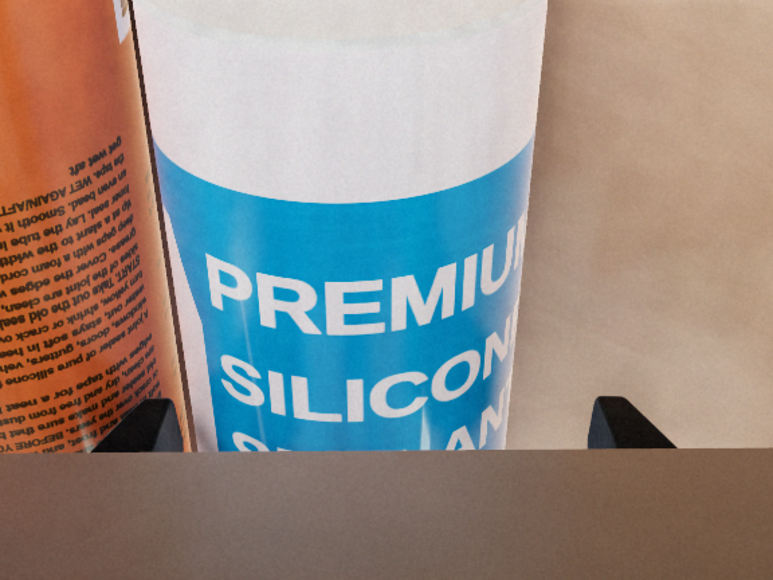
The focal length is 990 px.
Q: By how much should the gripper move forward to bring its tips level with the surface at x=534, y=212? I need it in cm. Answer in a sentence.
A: The approach-axis offset between the TCP and the surface at x=534, y=212 is 2.3 cm.
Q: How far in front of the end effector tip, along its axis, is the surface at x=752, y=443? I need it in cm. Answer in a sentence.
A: The approach depth from the fingertips to the surface at x=752, y=443 is about 1.6 cm.
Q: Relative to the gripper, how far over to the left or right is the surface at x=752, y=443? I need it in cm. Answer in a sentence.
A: The side offset from the fingertips to the surface at x=752, y=443 works out to 6.4 cm right.
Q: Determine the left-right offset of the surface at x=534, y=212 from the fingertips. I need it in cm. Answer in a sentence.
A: The side-to-side move that centers the gripper on the surface at x=534, y=212 is 2.3 cm right.
